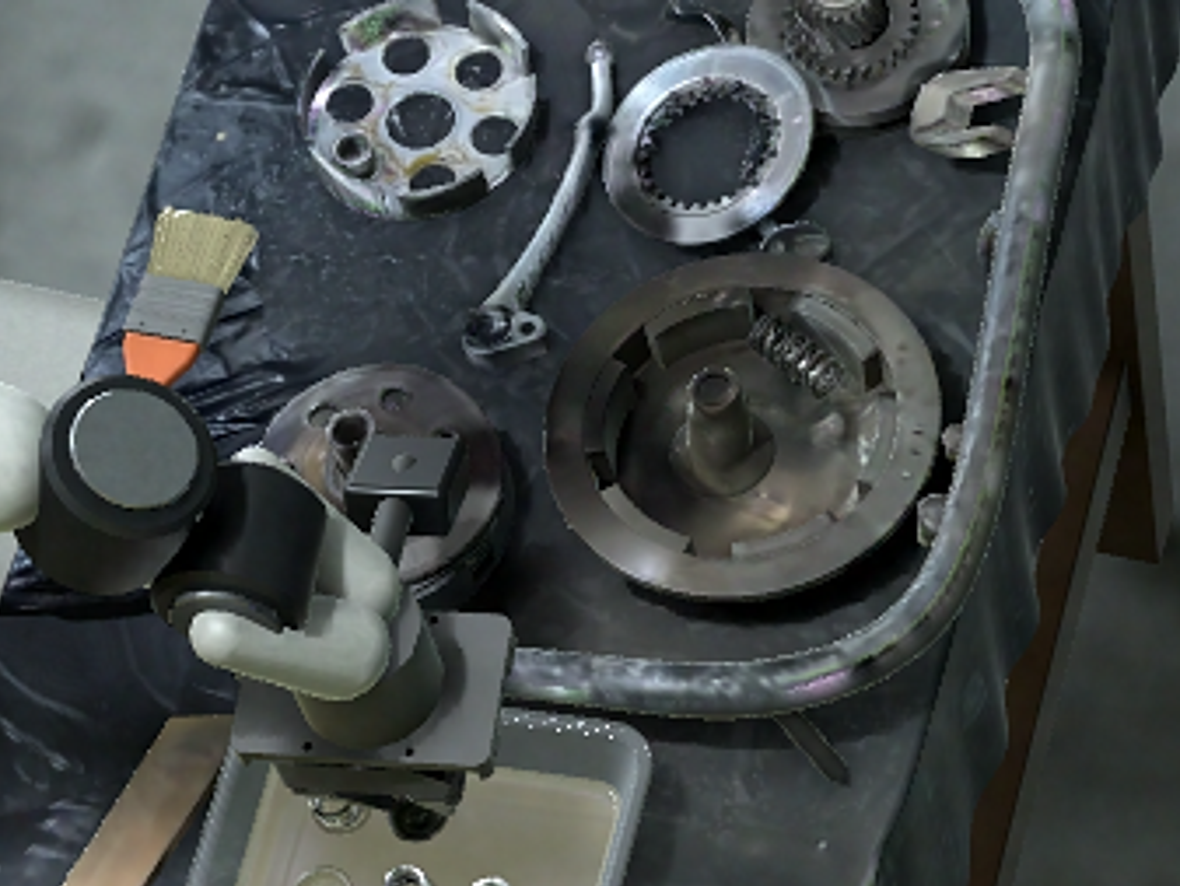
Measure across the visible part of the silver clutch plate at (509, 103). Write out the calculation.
Real span ≈ 11.0 cm
Edge pixels: (295, 110), (534, 110)
Span in the image = 534 - 295 = 239 px
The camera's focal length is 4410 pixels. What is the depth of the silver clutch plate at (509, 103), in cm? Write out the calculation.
Depth = focal length · real span / span in the image = 4410 · 11.0 / 239 = 203.0 cm
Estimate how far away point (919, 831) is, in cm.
181.3
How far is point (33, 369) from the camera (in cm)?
261.3
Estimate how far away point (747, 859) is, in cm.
177.9
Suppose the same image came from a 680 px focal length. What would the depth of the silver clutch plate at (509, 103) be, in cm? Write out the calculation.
Depth = focal length · real span / span in the image = 680 · 11.0 / 239 = 31.3 cm
